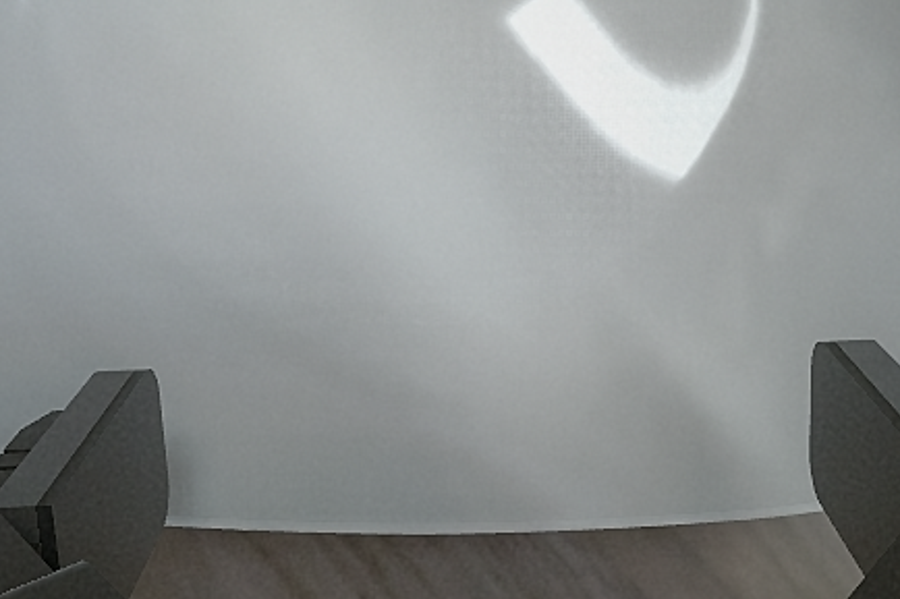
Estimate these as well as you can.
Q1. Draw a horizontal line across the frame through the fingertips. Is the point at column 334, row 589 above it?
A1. No.

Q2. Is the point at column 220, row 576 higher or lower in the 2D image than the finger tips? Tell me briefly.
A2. In the 2D image, the point at column 220, row 576 appears lower than the finger tips.

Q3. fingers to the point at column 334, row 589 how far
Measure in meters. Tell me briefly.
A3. Roughly 0.083 meters.

